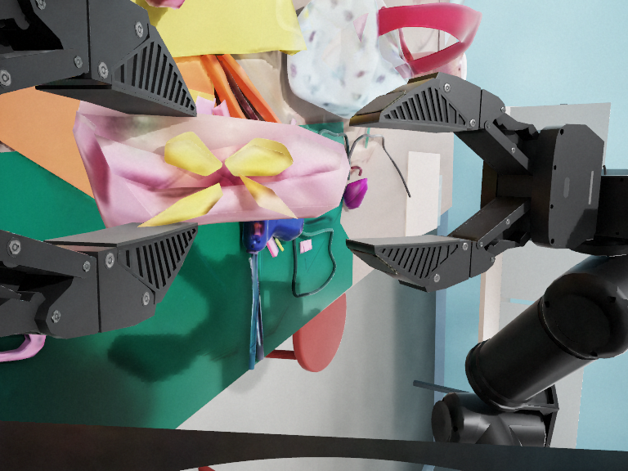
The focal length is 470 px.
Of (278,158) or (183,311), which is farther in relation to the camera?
(183,311)

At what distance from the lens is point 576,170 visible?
1.001 ft

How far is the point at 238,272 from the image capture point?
54.8 cm

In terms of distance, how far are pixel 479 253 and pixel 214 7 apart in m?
0.349

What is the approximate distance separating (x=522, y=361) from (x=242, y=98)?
1.322 feet

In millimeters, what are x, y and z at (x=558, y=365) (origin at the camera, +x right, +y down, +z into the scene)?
(233, 124, 451)

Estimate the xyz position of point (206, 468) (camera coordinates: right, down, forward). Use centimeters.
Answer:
(-37.9, 82.0, 166.3)

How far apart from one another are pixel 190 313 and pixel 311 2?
15.27 inches

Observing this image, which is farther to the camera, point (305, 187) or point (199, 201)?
point (305, 187)

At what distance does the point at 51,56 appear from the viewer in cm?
11.1

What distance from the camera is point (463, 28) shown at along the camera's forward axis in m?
0.587

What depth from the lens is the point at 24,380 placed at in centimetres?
33.5

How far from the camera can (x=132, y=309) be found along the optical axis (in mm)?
155

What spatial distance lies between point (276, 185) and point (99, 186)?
7.6cm

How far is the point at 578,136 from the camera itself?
30.1 centimetres

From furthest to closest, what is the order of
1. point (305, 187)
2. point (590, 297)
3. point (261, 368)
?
point (261, 368) → point (590, 297) → point (305, 187)

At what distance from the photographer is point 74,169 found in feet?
1.166
